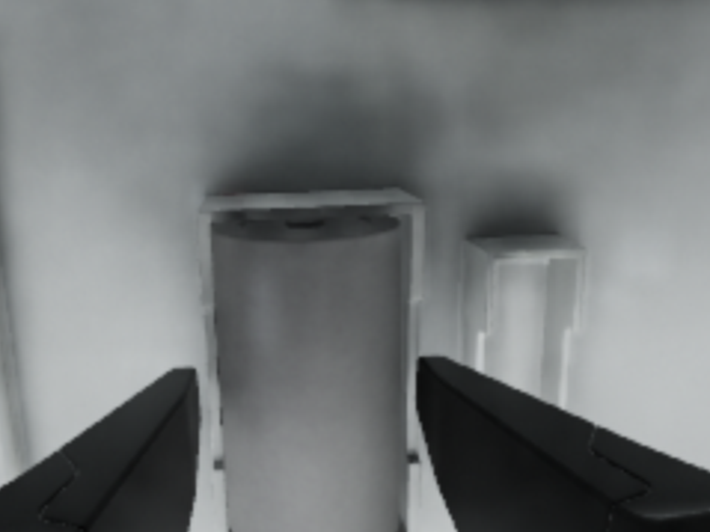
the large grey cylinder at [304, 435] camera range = 4.0 in.
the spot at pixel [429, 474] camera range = 5.6 in.
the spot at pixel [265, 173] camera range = 4.8 in.
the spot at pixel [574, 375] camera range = 5.6 in.
